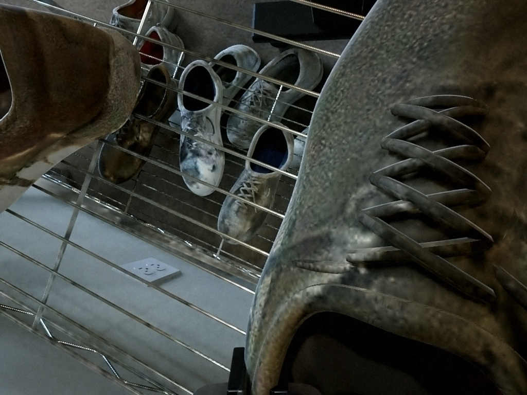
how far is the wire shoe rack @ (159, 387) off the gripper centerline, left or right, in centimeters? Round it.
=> 8 centimeters to the left
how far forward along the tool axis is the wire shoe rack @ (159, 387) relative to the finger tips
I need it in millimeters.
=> 129 millimeters
